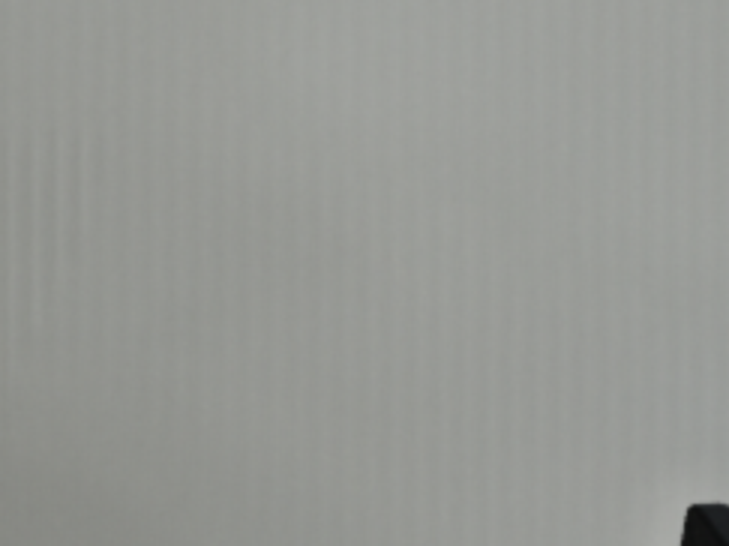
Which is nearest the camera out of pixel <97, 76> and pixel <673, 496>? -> Pixel <97, 76> is nearer the lens.
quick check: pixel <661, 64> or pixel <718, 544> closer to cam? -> Pixel <718, 544> is the nearer one.
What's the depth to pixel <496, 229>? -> About 191 millimeters.
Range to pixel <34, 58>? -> It's roughly 171 millimeters from the lens.
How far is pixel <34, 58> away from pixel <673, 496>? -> Estimated: 100 millimeters.
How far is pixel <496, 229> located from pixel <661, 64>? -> My estimate is 33 millimeters.
